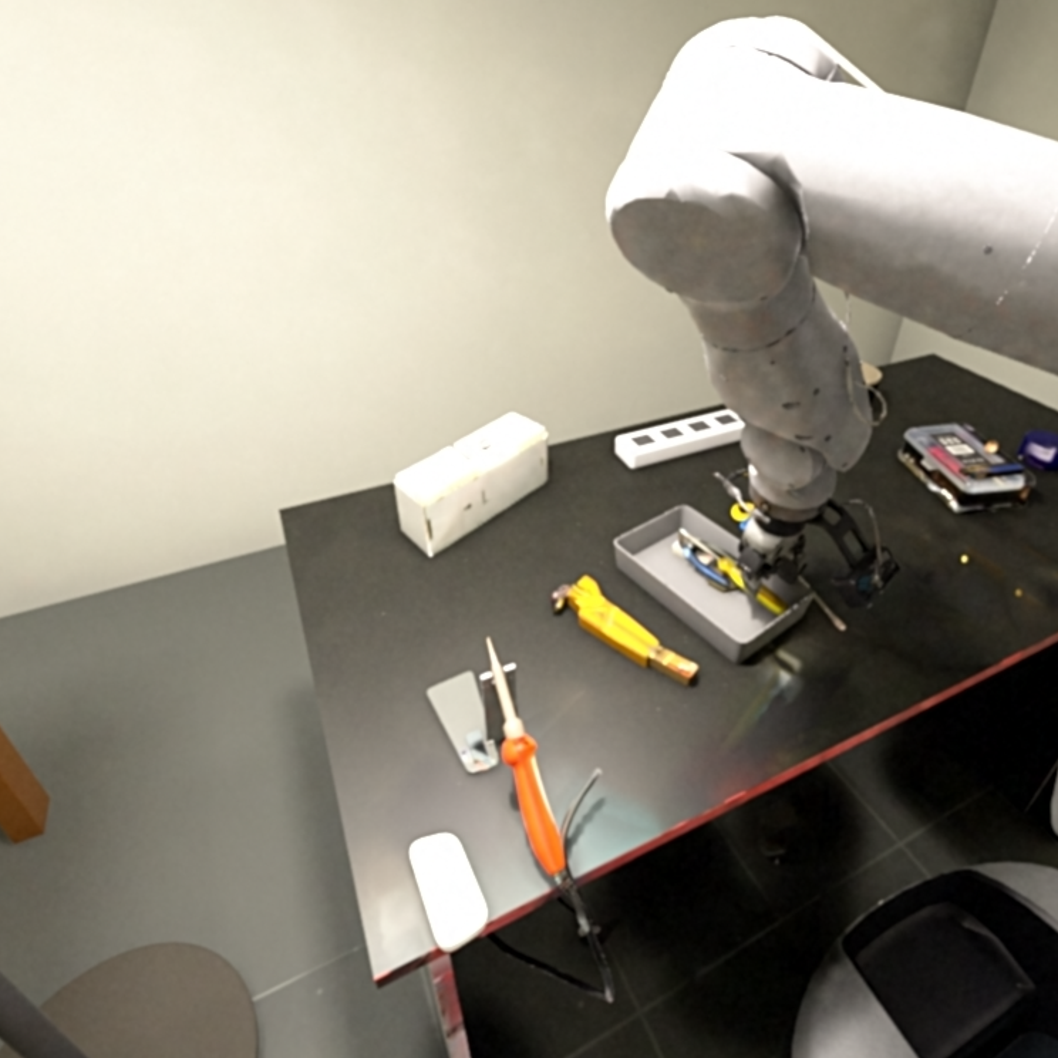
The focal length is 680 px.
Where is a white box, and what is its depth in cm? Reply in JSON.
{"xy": [431, 489], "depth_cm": 85.2}
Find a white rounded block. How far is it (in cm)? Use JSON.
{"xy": [442, 861], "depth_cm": 55.2}
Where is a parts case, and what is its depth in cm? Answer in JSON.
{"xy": [950, 450], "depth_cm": 102.4}
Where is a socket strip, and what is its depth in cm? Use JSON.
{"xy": [673, 445], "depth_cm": 106.6}
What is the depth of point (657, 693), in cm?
70.6
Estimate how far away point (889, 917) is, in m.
1.028
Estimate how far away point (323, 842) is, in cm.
135.0
